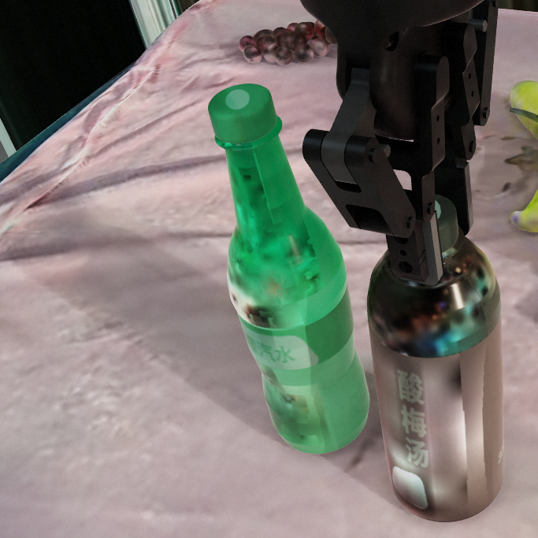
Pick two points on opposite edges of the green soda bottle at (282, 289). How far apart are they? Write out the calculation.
Physical size ≈ 6.1 cm
Edge pixels: (234, 306), (346, 269)
Size in the image = sqrt((346 - 234)^2 + (306 - 269)^2) = 118 px
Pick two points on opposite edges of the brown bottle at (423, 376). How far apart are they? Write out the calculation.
Physical size ≈ 6.3 cm
Edge pixels: (375, 381), (503, 369)
Size in the image = sqrt((503 - 375)^2 + (381 - 369)^2) = 129 px
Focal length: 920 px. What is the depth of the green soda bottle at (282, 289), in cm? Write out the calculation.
Depth = focal length * physical size / size in the image = 920 * 6.1 / 118 = 47.6 cm
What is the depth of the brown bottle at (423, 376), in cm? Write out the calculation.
Depth = focal length * physical size / size in the image = 920 * 6.3 / 129 = 44.9 cm
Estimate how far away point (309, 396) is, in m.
0.511
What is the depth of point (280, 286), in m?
0.457
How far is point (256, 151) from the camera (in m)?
0.424
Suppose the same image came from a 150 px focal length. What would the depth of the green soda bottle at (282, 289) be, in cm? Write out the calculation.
Depth = focal length * physical size / size in the image = 150 * 6.1 / 118 = 7.8 cm
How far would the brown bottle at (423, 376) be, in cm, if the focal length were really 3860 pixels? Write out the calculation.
Depth = focal length * physical size / size in the image = 3860 * 6.3 / 129 = 188.5 cm
